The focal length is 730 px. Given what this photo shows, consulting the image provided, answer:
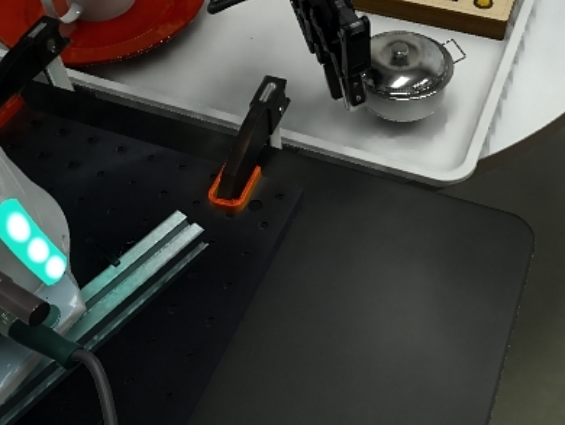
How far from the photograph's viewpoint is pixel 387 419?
0.415 meters

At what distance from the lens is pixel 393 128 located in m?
0.743

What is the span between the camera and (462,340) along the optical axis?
44.0 centimetres

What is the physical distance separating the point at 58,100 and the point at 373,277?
0.297 m

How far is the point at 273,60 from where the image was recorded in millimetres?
820

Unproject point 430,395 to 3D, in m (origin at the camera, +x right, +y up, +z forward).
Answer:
(0.086, -0.105, 0.421)

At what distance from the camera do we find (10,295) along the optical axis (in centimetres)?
35.1

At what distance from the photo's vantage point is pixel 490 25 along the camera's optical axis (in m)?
0.798

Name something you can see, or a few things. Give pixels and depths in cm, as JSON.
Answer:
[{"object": "low steel pot", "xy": [413, 108], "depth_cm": 69.8}]

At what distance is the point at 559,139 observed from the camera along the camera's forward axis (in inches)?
66.27

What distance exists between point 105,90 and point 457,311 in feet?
1.584

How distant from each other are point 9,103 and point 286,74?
325 millimetres

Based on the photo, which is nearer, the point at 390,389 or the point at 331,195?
the point at 390,389

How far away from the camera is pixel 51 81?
613mm

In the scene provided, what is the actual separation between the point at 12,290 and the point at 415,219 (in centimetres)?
26.1

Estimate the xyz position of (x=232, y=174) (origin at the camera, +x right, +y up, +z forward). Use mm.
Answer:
(-33, 25, 488)

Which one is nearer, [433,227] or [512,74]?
[433,227]
